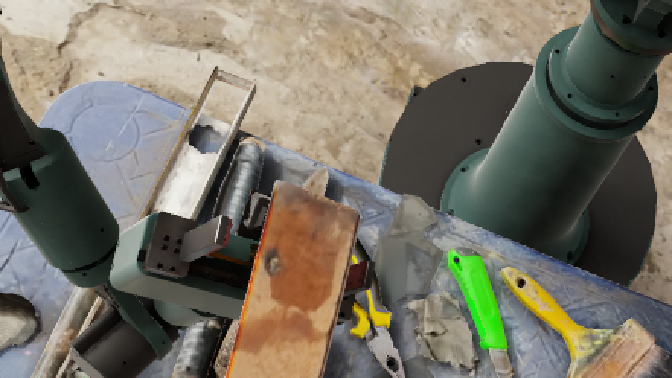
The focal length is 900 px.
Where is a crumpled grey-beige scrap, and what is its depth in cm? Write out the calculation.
Pixel: (442, 316)
Edge pixels: (430, 294), (453, 367)
Span in pixels = sqrt((453 - 430)^2 + (367 - 294)^2) = 77 px
Physical span: about 8.1 cm
Depth = focal length * physical span / span in pixels = 900 * 8.1 / 77 = 94.7 cm
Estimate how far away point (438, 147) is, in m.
1.502
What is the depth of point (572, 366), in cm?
96.2
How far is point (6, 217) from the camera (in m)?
0.907
